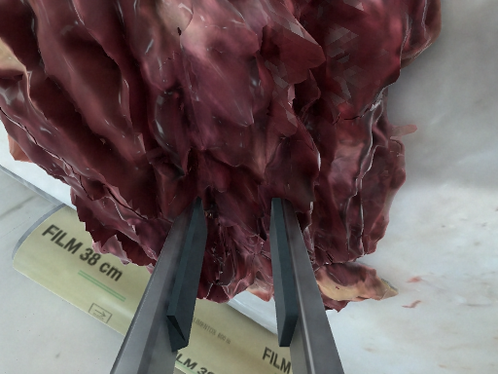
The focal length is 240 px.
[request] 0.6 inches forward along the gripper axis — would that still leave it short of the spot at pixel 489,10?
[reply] yes
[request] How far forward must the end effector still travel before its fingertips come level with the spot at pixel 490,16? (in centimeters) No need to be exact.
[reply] Estimated 3 centimeters.
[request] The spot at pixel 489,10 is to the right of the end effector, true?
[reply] yes
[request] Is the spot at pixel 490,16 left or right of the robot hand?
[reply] My answer: right.
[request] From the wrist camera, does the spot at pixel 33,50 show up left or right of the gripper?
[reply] Easy: left.
